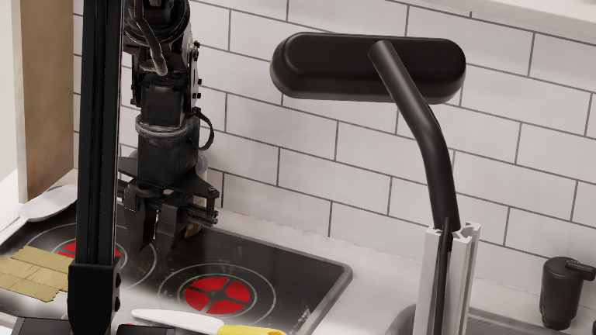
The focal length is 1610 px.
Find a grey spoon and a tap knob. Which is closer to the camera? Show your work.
Grey spoon: at (47, 210), depth ≈ 133.4 cm
Tap knob: at (573, 274), depth ≈ 121.0 cm
Compare the depths: 121.0 < 133.4
Closer: tap knob
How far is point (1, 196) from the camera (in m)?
1.366
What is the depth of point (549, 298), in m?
1.221
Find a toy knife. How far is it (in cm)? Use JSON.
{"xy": [191, 320], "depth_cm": 120.3}
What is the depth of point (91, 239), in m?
0.892
